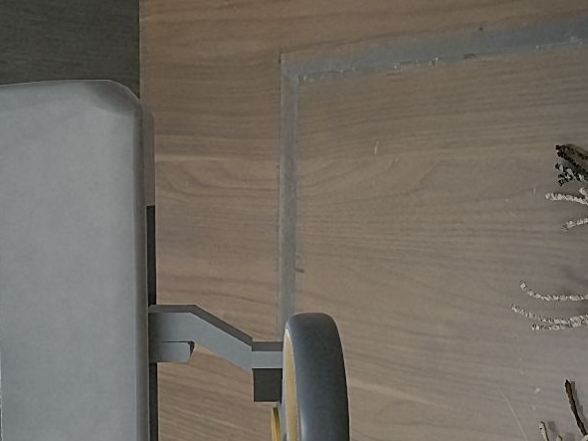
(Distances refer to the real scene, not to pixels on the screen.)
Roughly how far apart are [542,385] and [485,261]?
0.09m

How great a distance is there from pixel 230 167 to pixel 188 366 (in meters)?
0.20

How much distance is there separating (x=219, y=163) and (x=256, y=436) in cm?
24.1

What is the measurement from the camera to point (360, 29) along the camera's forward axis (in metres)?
0.78

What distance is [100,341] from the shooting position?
272mm

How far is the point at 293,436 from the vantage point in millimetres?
239

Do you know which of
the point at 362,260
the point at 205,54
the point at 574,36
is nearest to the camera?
the point at 574,36

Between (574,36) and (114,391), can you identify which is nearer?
(114,391)

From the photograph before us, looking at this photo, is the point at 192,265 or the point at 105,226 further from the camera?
the point at 192,265

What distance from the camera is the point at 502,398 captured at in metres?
0.69

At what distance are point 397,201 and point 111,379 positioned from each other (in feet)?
1.65

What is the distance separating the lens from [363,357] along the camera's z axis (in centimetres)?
78.4

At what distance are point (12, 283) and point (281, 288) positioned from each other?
0.59m

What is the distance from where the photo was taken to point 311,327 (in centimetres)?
21.1

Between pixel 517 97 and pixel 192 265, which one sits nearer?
pixel 517 97

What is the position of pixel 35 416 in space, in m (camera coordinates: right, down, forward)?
(-0.070, 0.053, 0.272)

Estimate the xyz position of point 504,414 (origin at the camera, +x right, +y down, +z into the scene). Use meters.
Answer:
(0.141, 0.130, 0.687)

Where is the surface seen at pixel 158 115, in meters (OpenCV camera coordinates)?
(-0.128, -0.099, 0.978)

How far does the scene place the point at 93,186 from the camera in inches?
10.66

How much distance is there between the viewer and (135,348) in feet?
0.90

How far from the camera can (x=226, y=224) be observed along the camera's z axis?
905 millimetres

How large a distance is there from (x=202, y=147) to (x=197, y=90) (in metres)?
0.05

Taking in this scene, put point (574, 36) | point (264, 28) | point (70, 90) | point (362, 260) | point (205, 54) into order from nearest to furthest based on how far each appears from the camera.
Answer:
point (70, 90), point (574, 36), point (362, 260), point (264, 28), point (205, 54)
